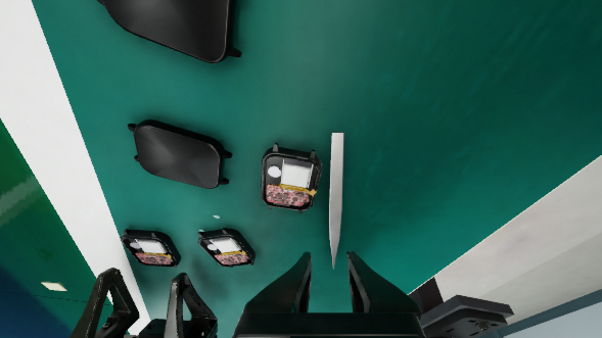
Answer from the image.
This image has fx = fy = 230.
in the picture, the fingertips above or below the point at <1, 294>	Above
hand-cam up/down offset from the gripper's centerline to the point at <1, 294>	Down 123 millimeters
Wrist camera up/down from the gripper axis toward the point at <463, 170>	Up
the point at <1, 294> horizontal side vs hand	Left
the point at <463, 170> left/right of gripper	Right
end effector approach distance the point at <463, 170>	12 millimeters
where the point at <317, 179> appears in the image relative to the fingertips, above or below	Above
